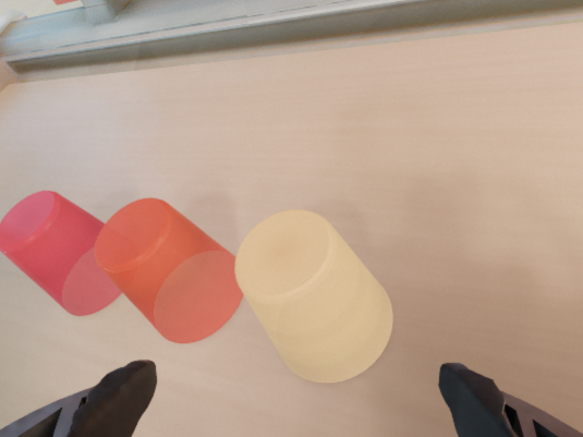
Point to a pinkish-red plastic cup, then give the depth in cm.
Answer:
[50,226], 33.0 cm

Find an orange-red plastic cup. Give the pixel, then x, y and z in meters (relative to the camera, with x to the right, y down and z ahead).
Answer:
(149, 246), at (-0.082, 0.016, 0.271)

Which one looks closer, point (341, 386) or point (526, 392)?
point (526, 392)

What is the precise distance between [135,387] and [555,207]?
0.265 meters

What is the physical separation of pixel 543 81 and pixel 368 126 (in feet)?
0.444

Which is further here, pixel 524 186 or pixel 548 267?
pixel 524 186

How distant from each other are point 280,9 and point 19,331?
1.349 feet

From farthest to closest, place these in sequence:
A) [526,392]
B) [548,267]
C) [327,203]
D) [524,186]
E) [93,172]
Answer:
[93,172] > [327,203] > [524,186] > [548,267] > [526,392]

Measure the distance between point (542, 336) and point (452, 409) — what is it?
0.151 metres

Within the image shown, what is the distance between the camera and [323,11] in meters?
0.491

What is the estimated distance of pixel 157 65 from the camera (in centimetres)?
65.7

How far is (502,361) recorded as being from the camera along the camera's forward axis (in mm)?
242

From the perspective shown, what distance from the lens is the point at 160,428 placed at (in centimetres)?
29.3

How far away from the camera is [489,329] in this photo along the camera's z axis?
0.254 meters

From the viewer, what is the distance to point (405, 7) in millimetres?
453

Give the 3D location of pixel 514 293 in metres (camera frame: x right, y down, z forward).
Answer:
(0.126, 0.043, 0.260)

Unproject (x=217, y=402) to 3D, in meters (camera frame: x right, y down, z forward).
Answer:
(-0.046, 0.114, 0.289)

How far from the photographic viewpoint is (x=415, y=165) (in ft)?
1.131

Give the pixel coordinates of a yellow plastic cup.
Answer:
(319, 269)

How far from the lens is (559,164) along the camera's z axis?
30.0 centimetres
